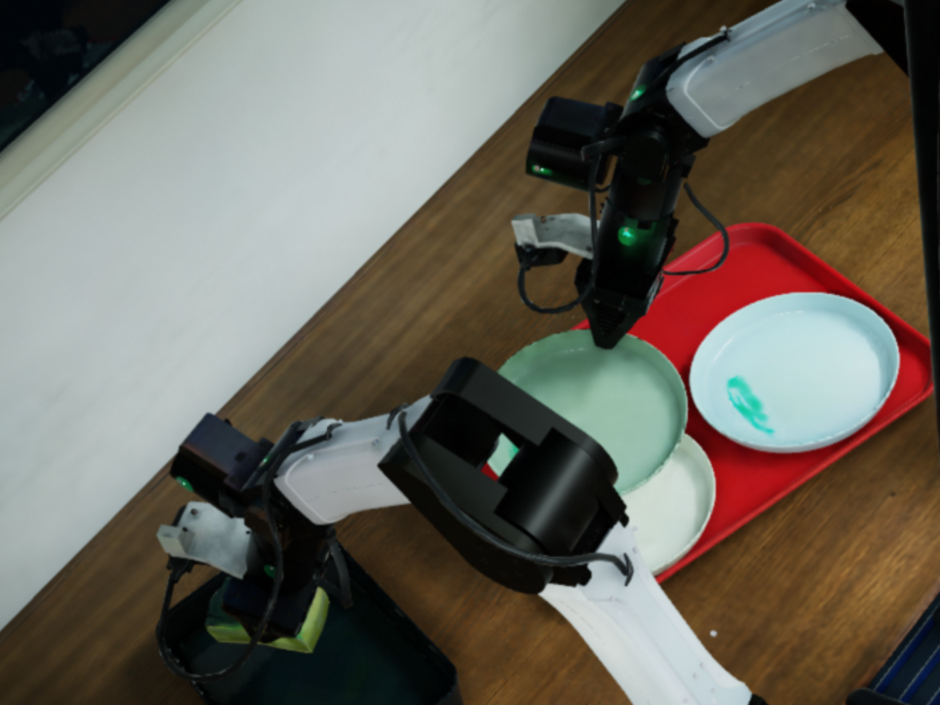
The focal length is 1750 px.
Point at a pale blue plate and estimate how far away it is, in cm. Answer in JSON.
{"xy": [783, 399], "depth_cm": 157.5}
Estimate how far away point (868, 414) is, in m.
1.508
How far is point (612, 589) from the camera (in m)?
1.090
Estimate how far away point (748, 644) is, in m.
1.432
